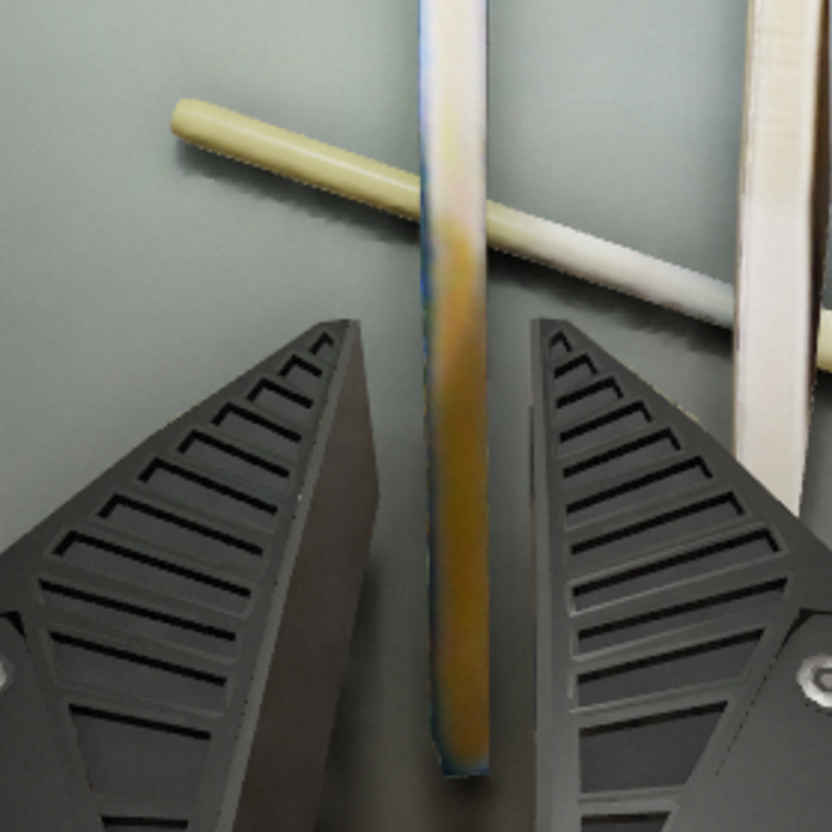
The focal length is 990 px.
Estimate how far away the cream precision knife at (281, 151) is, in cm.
12.5
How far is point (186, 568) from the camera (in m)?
0.082
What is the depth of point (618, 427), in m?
0.098
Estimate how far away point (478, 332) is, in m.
0.127
